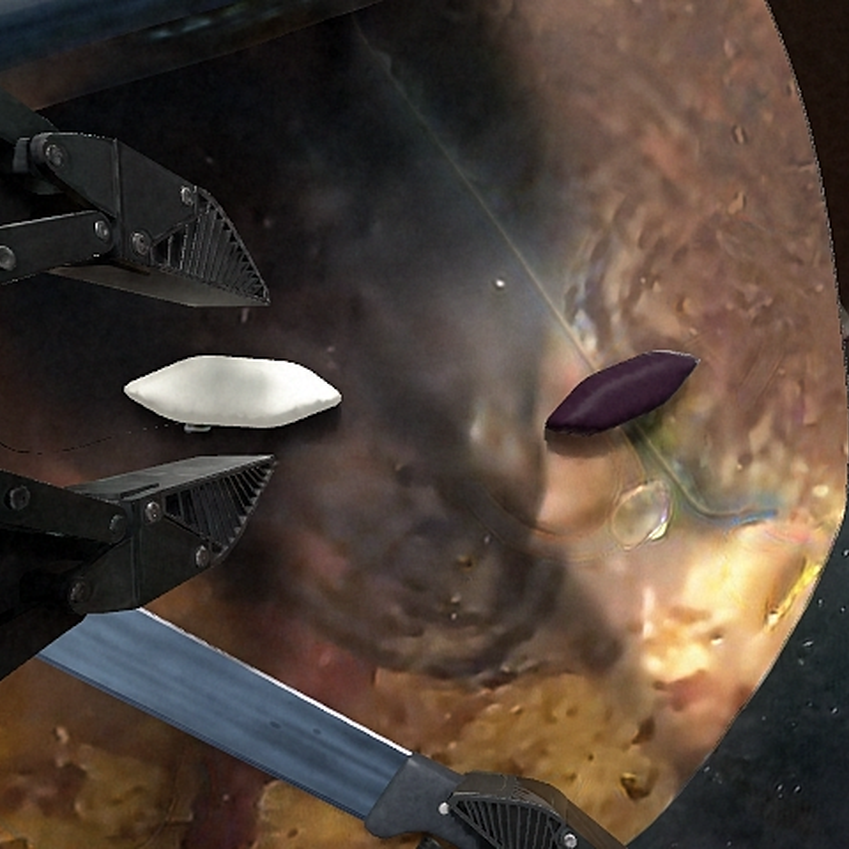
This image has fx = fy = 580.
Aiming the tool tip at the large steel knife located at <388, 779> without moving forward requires 1.6 inches to the right and 6.5 inches down.
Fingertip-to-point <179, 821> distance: 7.1 inches.
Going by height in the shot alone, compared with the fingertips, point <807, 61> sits higher.
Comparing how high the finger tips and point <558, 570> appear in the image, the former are higher.
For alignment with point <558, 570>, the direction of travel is right.
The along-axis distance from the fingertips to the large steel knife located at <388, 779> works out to 1.5 inches.
